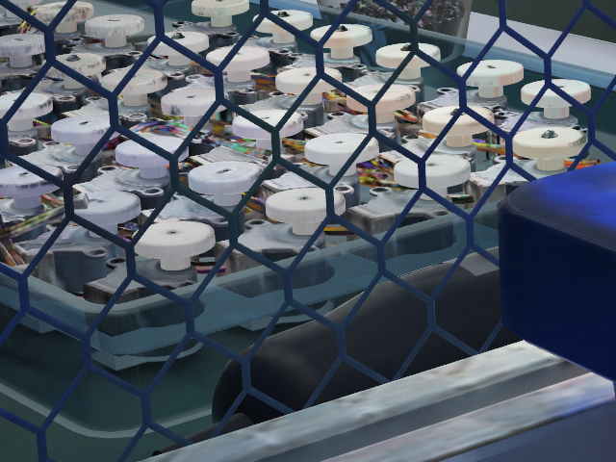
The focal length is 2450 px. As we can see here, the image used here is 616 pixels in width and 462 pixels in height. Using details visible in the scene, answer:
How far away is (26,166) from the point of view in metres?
0.407

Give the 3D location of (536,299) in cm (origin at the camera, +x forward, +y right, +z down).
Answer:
(41.4, 3.9, 1.2)

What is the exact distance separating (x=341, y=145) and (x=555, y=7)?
368 millimetres

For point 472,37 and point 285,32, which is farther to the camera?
point 472,37

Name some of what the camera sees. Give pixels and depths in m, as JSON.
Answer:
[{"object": "wire mesh guard", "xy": [533, 422], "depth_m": 0.437}]

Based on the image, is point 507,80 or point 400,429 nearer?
point 400,429

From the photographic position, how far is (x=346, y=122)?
78.6cm

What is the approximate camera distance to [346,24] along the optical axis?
2.893ft

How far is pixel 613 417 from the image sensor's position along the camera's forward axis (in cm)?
44.3

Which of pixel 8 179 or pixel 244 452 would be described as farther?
pixel 8 179

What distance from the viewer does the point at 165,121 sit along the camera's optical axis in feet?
2.581

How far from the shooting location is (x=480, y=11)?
1.072 metres

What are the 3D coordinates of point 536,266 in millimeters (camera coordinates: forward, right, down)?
(411, 38, 6)

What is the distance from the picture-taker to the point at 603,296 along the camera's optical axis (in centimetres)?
39.6

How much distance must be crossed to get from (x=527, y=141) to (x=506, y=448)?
296 millimetres

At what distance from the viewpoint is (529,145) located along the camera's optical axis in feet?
2.340

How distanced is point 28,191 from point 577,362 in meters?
0.325

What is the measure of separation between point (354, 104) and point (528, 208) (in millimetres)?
365
